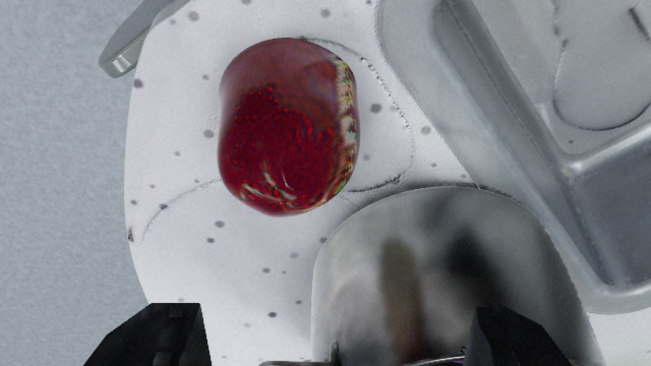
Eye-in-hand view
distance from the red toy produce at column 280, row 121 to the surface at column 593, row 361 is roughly 10.2 cm
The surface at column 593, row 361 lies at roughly 14.7 cm from the camera.
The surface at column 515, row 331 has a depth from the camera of 9.2 cm.
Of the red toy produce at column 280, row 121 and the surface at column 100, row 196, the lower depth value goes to the red toy produce at column 280, row 121.
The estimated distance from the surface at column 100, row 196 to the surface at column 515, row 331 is 88.9 cm.
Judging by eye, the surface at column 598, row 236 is 24.8 cm from the camera.
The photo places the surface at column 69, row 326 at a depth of 110.0 cm.
